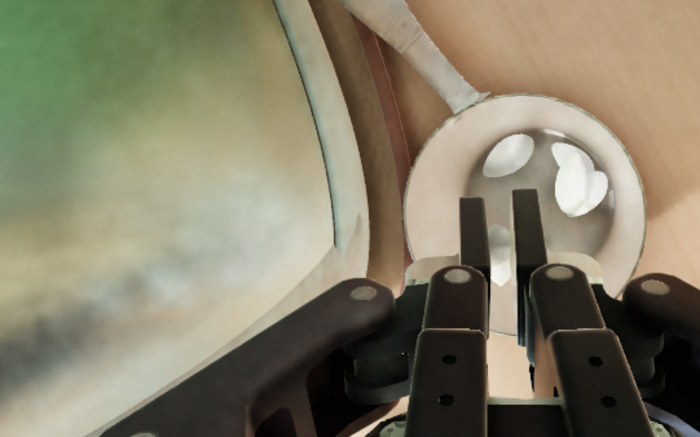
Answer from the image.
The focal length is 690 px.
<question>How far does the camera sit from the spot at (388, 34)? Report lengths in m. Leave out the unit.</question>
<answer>0.201</answer>
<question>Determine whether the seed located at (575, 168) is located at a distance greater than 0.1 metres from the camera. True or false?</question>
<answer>True</answer>
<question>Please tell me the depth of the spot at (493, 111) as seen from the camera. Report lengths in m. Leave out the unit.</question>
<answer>0.202</answer>
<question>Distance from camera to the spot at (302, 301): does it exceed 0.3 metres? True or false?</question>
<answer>False</answer>
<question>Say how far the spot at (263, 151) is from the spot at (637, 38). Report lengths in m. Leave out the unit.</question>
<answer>0.120</answer>
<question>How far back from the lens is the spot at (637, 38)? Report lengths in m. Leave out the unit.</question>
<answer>0.205</answer>
